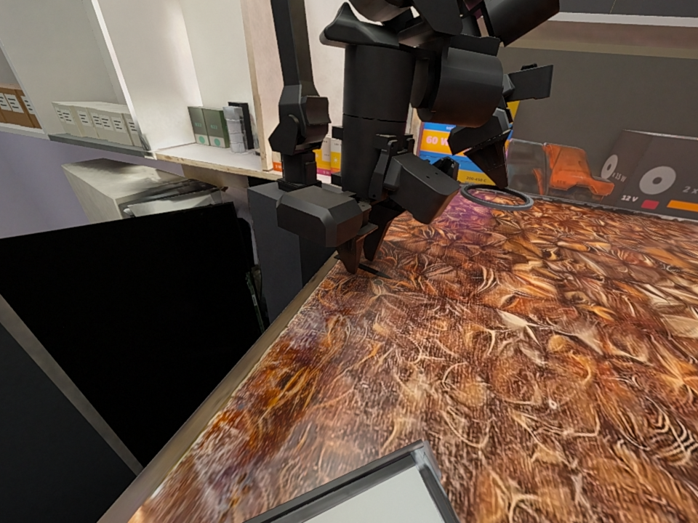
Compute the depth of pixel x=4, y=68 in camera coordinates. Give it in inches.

around 50.5 inches

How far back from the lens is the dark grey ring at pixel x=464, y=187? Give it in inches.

around 13.9 inches

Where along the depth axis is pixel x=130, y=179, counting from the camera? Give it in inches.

around 44.8 inches

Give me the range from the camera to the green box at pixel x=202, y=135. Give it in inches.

around 42.7 inches

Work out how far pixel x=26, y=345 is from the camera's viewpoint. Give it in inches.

around 12.3 inches

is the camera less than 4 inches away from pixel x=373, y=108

no

